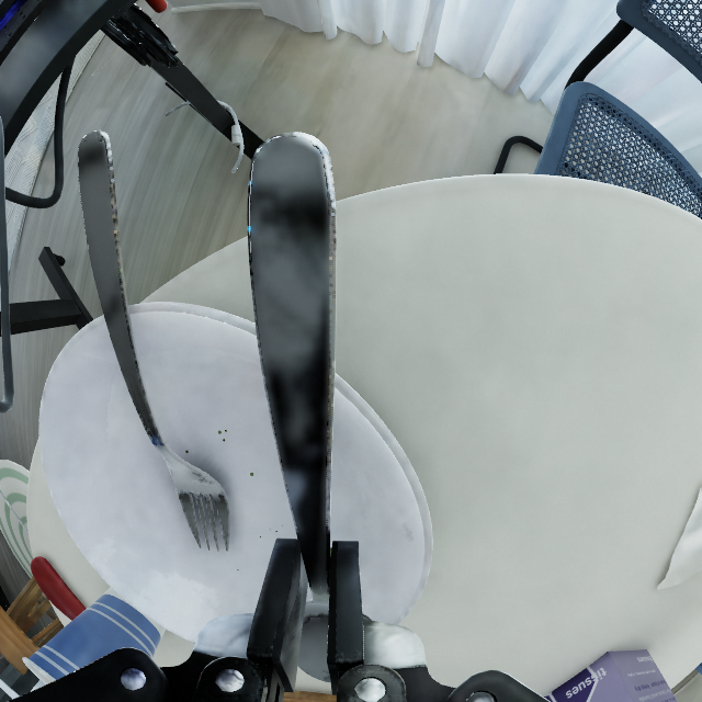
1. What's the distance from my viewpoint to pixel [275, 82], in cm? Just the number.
81.5
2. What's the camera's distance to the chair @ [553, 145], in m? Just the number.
0.389
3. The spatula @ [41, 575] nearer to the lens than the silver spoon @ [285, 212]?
no
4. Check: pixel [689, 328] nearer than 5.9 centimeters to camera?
no
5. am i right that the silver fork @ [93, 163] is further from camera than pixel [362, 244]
no
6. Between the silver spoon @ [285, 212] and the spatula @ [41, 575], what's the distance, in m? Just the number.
0.442
